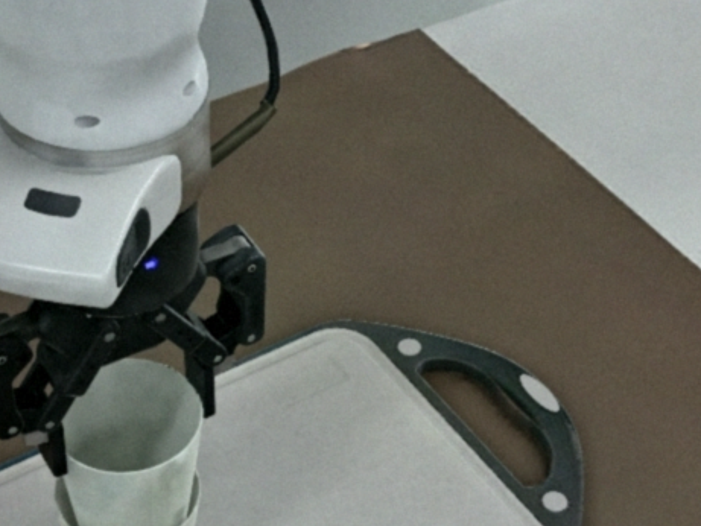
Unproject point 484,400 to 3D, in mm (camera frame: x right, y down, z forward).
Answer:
(86, 89, 1057)

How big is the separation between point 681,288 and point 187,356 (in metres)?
0.45

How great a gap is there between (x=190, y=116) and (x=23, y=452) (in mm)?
405

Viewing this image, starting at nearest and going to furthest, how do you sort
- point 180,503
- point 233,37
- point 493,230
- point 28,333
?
point 28,333 < point 180,503 < point 493,230 < point 233,37

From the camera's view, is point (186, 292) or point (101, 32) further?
point (186, 292)

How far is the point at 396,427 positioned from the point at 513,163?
11.73 inches

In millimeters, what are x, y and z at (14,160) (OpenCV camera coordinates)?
(-134, -41, 657)

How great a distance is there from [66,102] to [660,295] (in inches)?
23.99

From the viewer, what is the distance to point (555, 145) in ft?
4.13

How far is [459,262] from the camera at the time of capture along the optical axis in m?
1.15

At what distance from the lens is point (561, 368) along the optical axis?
108.3 centimetres

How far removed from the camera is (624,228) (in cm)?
119.1

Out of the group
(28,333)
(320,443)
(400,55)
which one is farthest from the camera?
(400,55)

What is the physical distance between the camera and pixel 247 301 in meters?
0.79

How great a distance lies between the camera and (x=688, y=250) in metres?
1.18

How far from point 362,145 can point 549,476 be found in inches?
13.66

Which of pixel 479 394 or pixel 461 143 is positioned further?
pixel 461 143

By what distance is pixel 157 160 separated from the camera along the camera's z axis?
65.6cm

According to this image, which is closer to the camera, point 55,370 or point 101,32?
point 101,32

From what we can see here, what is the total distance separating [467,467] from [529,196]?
0.28m

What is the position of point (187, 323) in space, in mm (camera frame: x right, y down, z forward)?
(-77, 28, 774)

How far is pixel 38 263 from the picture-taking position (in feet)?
2.08

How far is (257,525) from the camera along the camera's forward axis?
95.7cm
